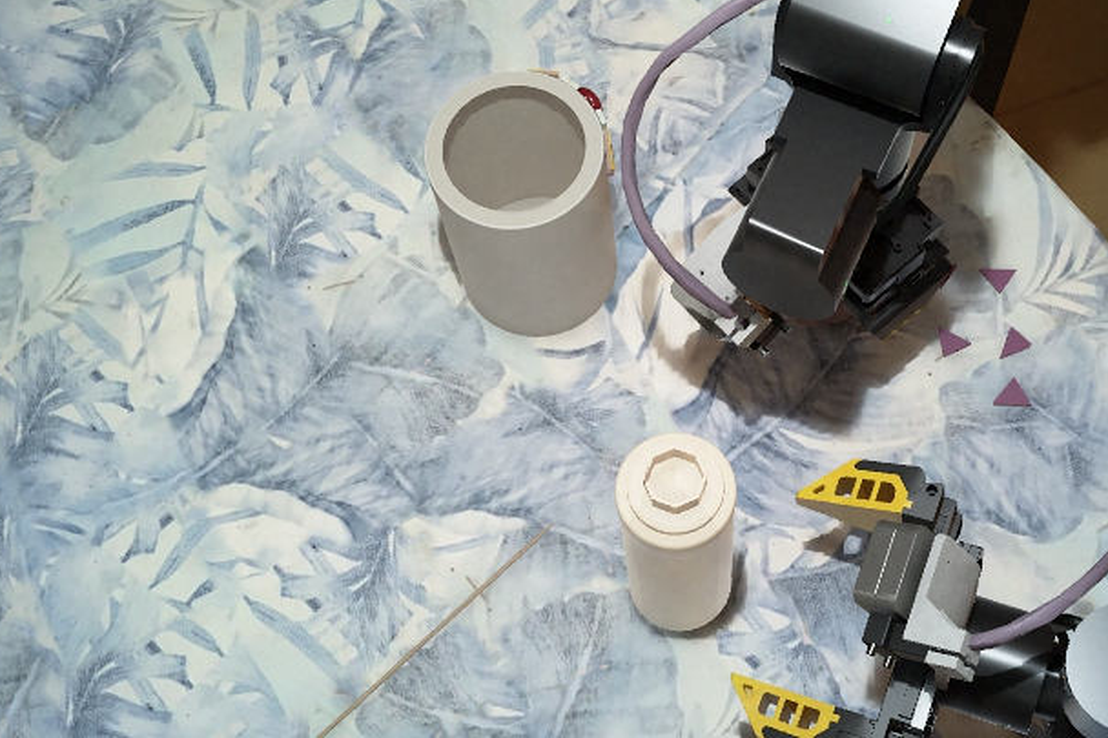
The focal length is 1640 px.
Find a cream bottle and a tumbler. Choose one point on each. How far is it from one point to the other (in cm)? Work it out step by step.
Cream bottle: at (677, 554), depth ≈ 76.7 cm
Tumbler: at (545, 197), depth ≈ 102.1 cm
Difference across the image ≈ 20.8 cm
Depth difference = 102.1 − 76.7 = 25.4 cm
Distance = √(difference across the image² + depth difference²) = √(20.8² + 25.4²) = 32.8 cm
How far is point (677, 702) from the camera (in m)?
0.907
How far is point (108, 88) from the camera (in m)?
1.059
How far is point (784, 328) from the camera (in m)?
0.846
